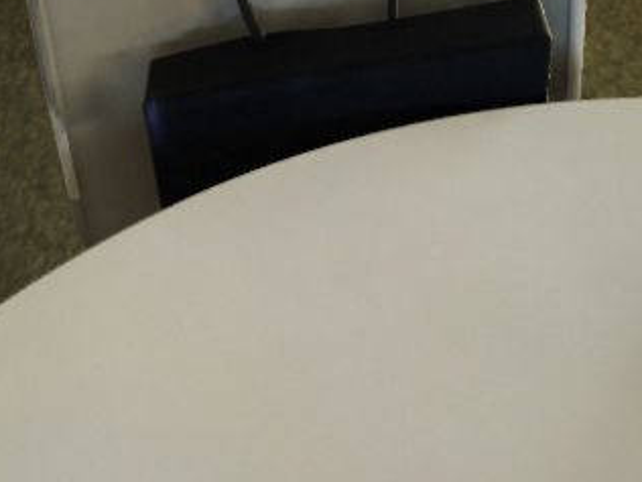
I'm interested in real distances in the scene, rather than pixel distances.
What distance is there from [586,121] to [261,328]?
0.959 feet

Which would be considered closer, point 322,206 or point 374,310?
point 374,310

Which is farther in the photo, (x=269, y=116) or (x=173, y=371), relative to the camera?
(x=269, y=116)

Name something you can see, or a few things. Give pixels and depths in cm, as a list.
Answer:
- black bag (224, 139): 80.5 cm

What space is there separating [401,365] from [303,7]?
1.199 ft

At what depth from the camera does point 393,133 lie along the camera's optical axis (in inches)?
29.67

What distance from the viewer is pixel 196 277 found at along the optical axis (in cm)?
68.3

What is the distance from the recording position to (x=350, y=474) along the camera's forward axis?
1.933 feet

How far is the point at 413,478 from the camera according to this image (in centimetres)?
58.5

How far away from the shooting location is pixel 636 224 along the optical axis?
688mm

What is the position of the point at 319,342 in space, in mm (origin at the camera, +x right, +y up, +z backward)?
(-1, -65, -645)

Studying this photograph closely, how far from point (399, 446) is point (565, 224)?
0.663 ft

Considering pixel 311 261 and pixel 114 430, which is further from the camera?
pixel 311 261

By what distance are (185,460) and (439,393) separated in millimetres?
158

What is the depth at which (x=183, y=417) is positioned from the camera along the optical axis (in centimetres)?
61.8

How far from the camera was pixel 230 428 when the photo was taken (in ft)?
2.01

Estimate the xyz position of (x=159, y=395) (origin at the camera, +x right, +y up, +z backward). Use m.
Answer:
(-0.100, -0.096, -0.629)

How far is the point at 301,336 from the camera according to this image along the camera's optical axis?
64.9 cm
